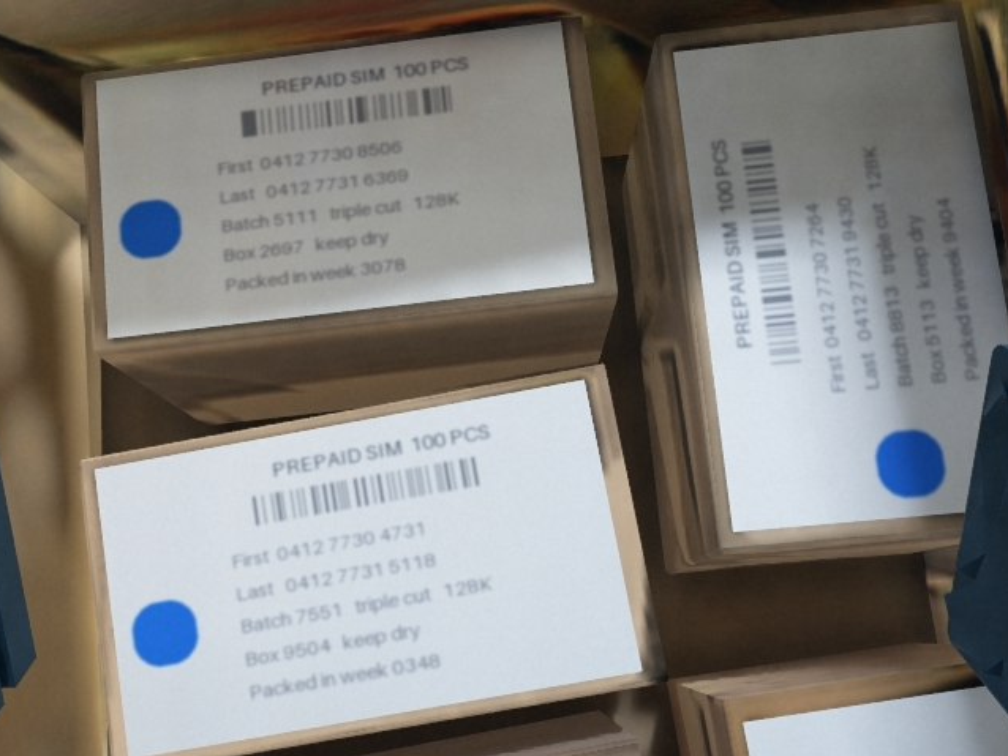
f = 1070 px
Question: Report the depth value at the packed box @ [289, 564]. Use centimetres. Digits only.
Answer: 16.1

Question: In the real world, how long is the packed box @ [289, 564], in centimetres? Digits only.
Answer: 8.3

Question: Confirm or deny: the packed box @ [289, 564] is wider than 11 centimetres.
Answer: no

